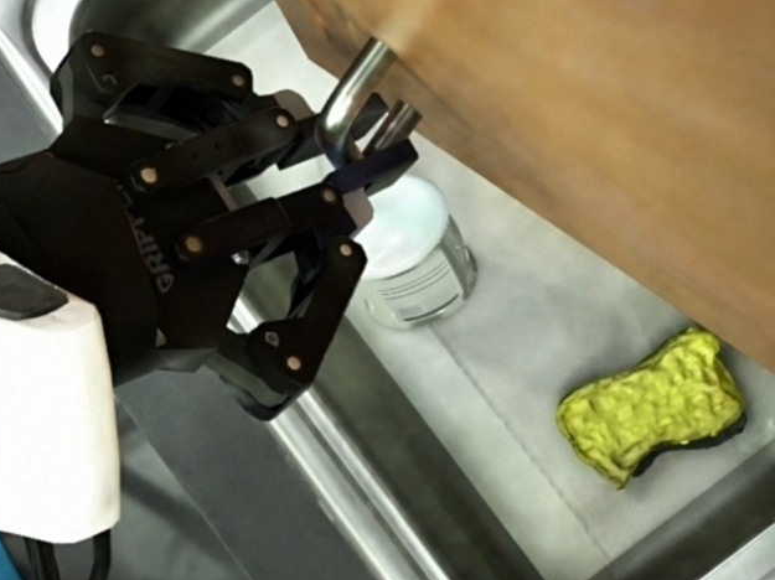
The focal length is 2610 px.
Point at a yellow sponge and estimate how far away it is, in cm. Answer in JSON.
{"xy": [652, 394], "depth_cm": 151.9}
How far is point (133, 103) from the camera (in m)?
0.821
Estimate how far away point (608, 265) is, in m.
1.564
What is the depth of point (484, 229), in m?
1.575
